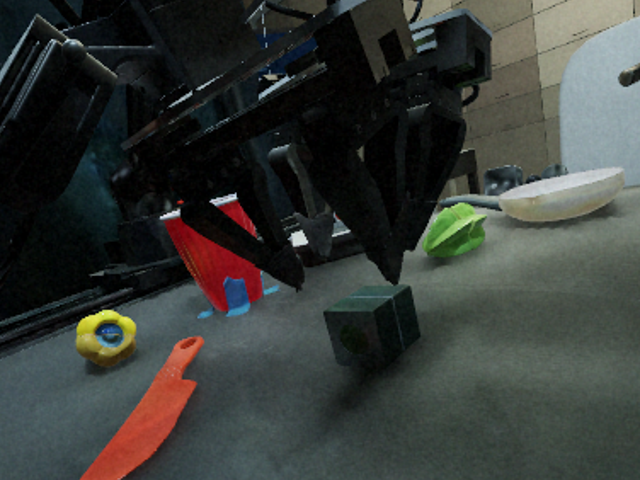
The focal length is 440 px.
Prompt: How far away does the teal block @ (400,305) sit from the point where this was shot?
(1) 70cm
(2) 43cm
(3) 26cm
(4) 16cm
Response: 3

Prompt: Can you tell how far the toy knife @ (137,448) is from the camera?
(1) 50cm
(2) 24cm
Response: 2

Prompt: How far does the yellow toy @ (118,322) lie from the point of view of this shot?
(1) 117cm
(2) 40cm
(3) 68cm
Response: 2

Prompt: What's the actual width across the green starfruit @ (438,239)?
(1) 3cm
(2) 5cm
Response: 2

